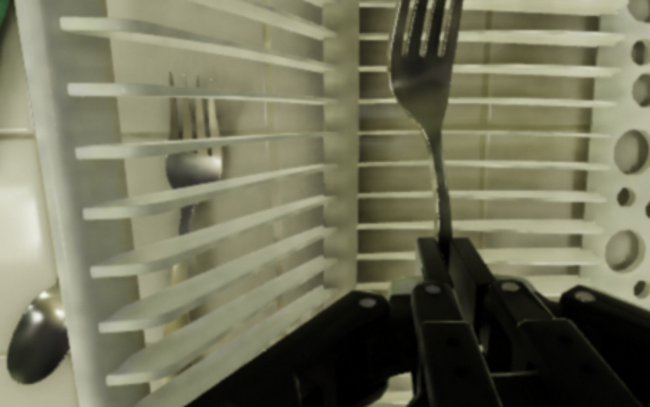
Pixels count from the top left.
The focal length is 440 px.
**Question:** How far is the fork @ [431, 70] from where the picture was taken in centimetres? No need to be exact. Use a full sentence.
**Answer:** The fork @ [431, 70] has a depth from the camera of 16 centimeters.

**Question:** How far is point [181, 133] from where the picture was taken in centimetres? No need to be exact. Use a full sentence.
**Answer:** Point [181, 133] has a depth from the camera of 23 centimeters.

**Question:** How far is point [274, 199] from where the picture was taken in centimetres? No need to be exact. Use a full sentence.
**Answer:** Point [274, 199] has a depth from the camera of 24 centimeters.

**Question:** How far is point [553, 390] from where the picture was taken in centimetres? No need to be exact. Use a full sentence.
**Answer:** Point [553, 390] has a depth from the camera of 8 centimeters.

**Question:** How far is point [249, 387] from where the picture was taken in centimetres? No need to be exact. Use a full sentence.
**Answer:** Point [249, 387] has a depth from the camera of 9 centimeters.

**Question:** How far is point [490, 171] from where the picture was taken in centimetres? No need to be exact. Use a full sentence.
**Answer:** Point [490, 171] has a depth from the camera of 23 centimeters.

**Question:** For this image, determine the depth of point [382, 76]. (in centimetres) No need to be exact. Use a full sentence.
**Answer:** Point [382, 76] sits 22 centimeters from the camera.

